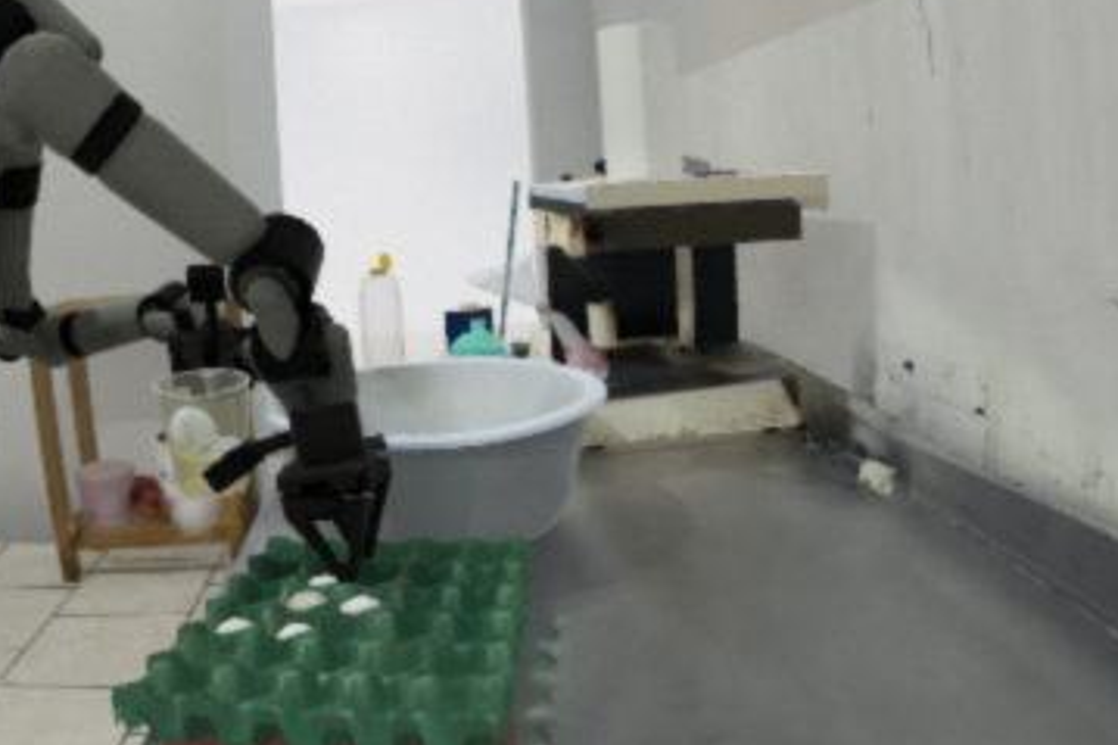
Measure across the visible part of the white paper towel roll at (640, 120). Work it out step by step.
Physical size ≈ 19.7 cm
Edges: (634, 25), (645, 180)
Size in the image = √((645 - 634)² + (180 - 25)²) = 155 px
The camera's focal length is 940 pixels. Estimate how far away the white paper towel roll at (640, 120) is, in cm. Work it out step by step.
Depth = focal length · physical size / size in the image = 940 · 19.7 / 155 = 119.5 cm
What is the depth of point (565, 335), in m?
1.386
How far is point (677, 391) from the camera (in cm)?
130.5
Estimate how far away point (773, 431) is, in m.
1.331
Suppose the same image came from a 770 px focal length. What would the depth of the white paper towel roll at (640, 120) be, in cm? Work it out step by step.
Depth = focal length · physical size / size in the image = 770 · 19.7 / 155 = 97.9 cm
